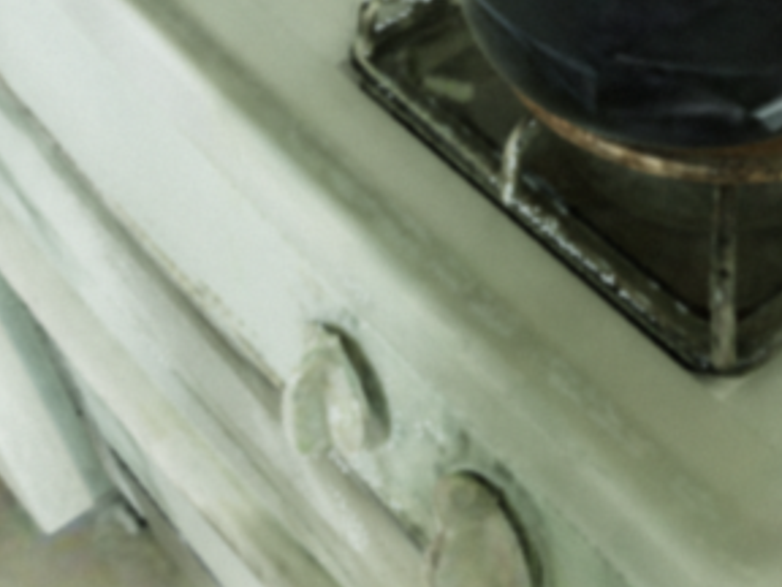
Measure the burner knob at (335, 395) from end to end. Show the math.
Physical span ~ 5.0 cm
Opposite edges: (335, 323), (335, 451)
Span in pixels = 451 - 323 = 128 px
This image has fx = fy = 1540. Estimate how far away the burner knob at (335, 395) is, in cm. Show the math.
Depth = focal length * physical span / span in pixels = 1540 * 5.0 / 128 = 60.2 cm
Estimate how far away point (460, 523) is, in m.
0.501
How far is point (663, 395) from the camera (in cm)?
49.1
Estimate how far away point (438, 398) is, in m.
0.527
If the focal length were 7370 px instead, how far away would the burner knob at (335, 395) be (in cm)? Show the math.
Depth = focal length * physical span / span in pixels = 7370 * 5.0 / 128 = 287.9 cm
